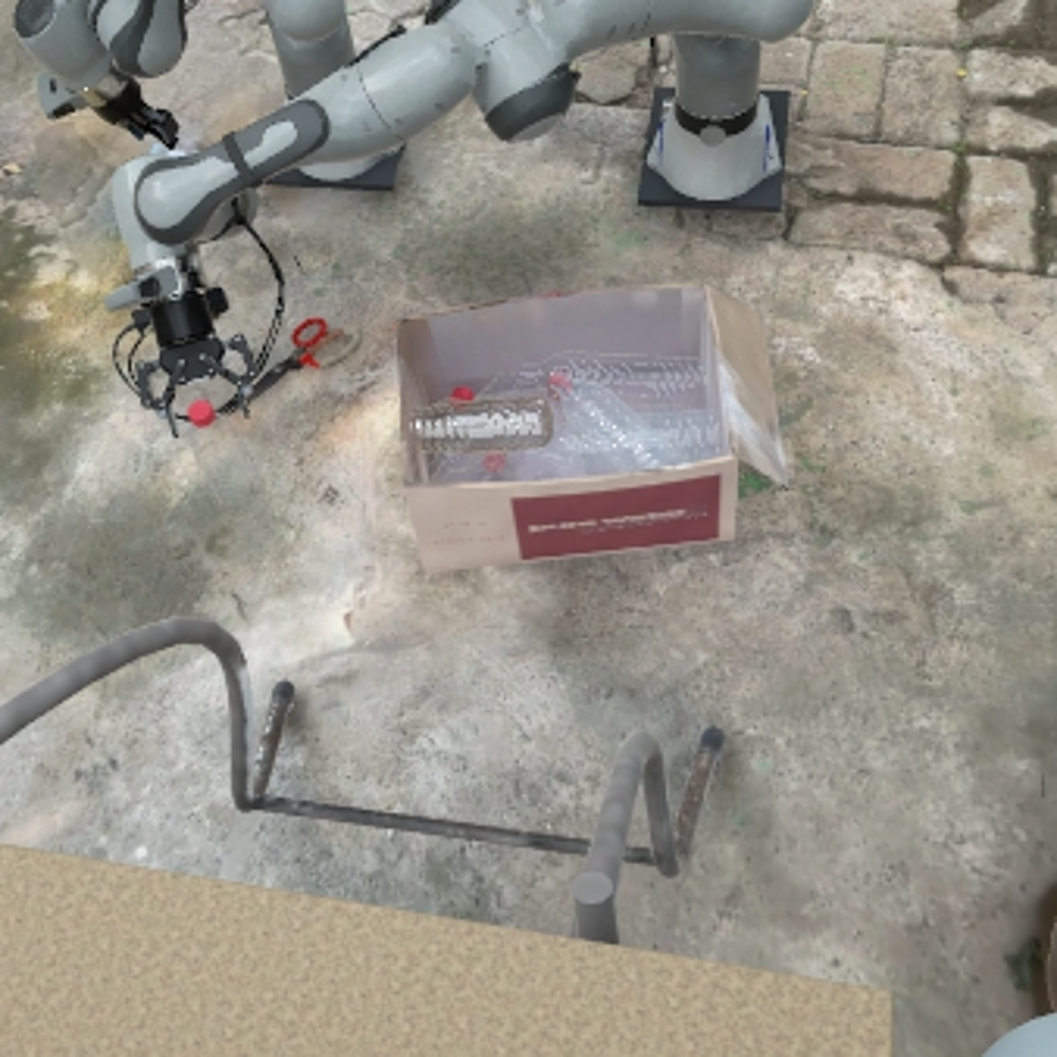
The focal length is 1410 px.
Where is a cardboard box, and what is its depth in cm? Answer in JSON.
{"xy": [451, 505], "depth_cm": 161.4}
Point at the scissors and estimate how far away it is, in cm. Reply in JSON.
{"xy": [301, 351], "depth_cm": 195.5}
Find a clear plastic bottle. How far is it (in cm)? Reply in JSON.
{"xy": [517, 426], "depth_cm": 165.3}
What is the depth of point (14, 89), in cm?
239.0
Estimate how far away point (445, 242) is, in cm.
204.3
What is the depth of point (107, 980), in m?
0.76
